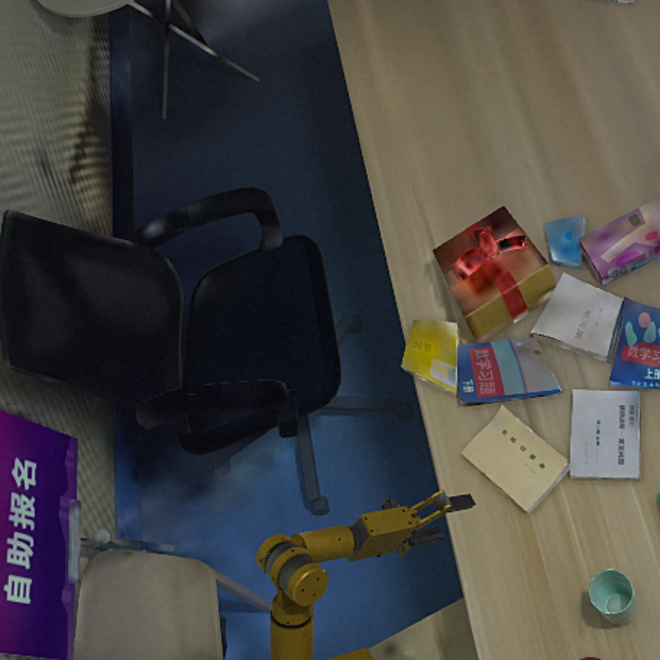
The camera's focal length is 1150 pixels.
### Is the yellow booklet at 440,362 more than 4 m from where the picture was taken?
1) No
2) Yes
1

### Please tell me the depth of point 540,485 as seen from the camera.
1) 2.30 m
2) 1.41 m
1

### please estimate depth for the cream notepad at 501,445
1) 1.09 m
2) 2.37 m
2

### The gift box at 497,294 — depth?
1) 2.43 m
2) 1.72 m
1

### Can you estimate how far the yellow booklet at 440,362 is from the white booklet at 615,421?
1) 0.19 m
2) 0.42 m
2

